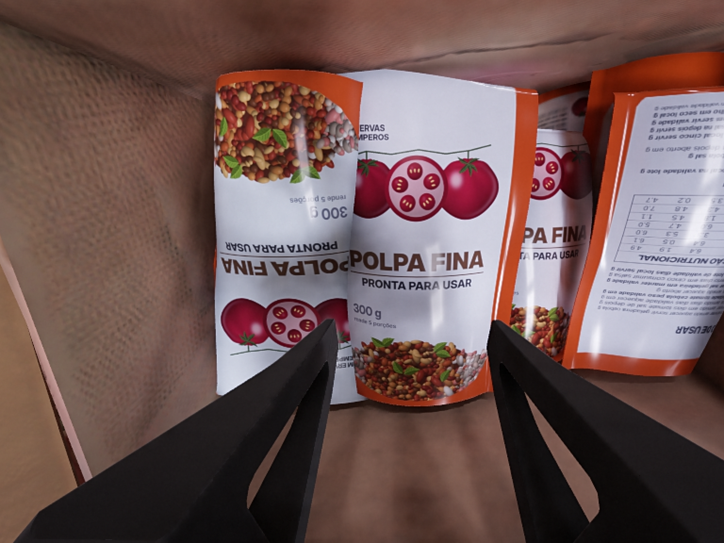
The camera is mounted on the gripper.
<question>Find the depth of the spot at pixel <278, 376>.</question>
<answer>Estimated at 2.9 inches.</answer>
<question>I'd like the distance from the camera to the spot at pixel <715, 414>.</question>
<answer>It's roughly 5.6 inches from the lens.</answer>
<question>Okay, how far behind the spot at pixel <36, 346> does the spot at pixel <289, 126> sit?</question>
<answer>1.2 inches, approximately.</answer>
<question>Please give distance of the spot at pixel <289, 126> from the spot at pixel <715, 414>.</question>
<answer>Roughly 10.4 inches.</answer>
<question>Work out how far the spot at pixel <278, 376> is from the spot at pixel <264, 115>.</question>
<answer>4.3 inches</answer>
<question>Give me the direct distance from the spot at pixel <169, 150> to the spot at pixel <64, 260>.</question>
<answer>About 2.6 inches, straight-line.</answer>
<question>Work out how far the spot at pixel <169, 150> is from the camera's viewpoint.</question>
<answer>Its depth is about 6.0 inches.</answer>
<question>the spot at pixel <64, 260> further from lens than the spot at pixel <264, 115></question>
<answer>no</answer>
